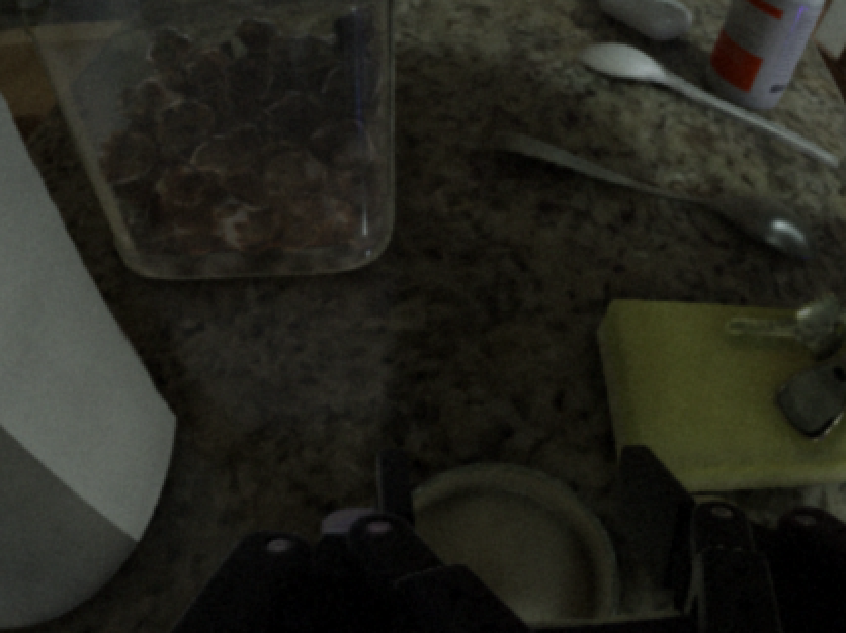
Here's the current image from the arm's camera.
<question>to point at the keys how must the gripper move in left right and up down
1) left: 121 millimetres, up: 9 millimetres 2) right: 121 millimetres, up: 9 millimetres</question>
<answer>2) right: 121 millimetres, up: 9 millimetres</answer>
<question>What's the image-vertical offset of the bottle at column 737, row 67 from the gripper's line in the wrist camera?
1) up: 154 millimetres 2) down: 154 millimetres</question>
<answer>1) up: 154 millimetres</answer>
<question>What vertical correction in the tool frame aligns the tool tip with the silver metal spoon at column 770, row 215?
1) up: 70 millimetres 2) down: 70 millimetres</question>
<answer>1) up: 70 millimetres</answer>
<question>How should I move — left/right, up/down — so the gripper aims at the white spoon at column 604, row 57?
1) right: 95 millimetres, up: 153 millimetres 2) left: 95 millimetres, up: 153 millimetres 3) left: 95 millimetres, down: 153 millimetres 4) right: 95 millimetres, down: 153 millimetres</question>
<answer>1) right: 95 millimetres, up: 153 millimetres</answer>
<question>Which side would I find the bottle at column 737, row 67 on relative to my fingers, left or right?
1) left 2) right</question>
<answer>2) right</answer>
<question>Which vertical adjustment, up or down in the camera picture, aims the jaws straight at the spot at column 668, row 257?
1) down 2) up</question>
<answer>2) up</answer>
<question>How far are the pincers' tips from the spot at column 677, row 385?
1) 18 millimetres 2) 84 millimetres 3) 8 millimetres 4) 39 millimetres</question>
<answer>2) 84 millimetres</answer>
